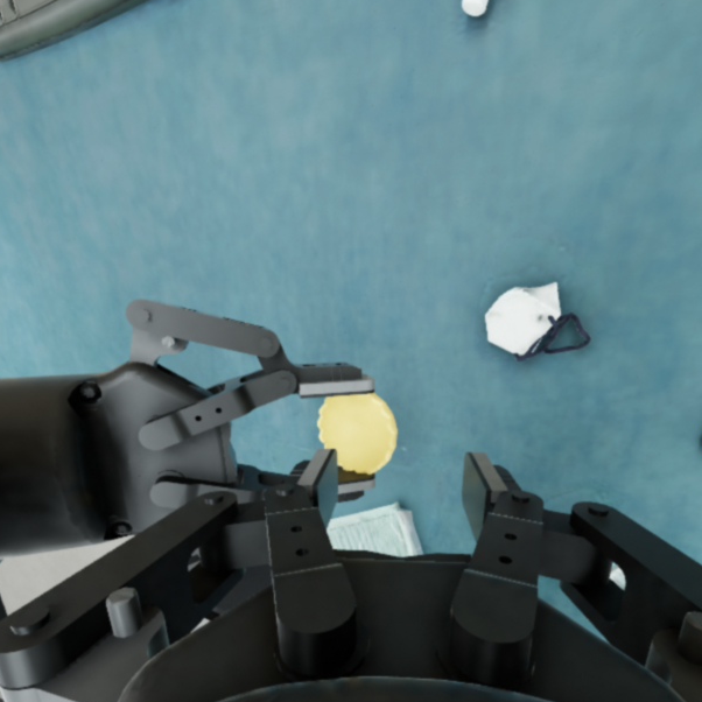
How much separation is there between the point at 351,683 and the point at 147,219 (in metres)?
0.486

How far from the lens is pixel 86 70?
1.511ft

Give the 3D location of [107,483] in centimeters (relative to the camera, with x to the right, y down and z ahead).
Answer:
(-10.4, 6.1, 17.2)

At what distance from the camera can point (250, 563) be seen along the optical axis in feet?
0.342

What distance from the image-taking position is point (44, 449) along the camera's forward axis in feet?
0.484

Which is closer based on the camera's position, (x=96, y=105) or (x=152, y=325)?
(x=152, y=325)

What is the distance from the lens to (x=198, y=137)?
0.407 metres

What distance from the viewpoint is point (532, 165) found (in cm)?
28.3

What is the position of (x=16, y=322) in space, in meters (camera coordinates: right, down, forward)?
(-0.438, -0.017, 0.587)

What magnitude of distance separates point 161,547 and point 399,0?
35.3cm

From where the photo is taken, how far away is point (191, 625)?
0.087 metres

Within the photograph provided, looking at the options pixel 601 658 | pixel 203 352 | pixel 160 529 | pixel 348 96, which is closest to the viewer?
pixel 601 658

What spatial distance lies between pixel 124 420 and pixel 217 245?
26.4 cm

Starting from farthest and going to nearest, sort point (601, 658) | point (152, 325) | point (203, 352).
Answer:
1. point (203, 352)
2. point (152, 325)
3. point (601, 658)

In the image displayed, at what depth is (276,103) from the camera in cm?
36.7

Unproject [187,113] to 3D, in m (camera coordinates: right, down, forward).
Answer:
(-0.136, -0.184, 0.410)

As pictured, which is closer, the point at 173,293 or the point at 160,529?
the point at 160,529

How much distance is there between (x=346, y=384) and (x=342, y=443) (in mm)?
48

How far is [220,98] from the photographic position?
392mm

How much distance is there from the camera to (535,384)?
286 mm

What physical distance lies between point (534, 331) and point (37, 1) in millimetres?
512

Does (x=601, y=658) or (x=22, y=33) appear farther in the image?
(x=22, y=33)

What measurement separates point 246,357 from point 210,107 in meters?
0.202
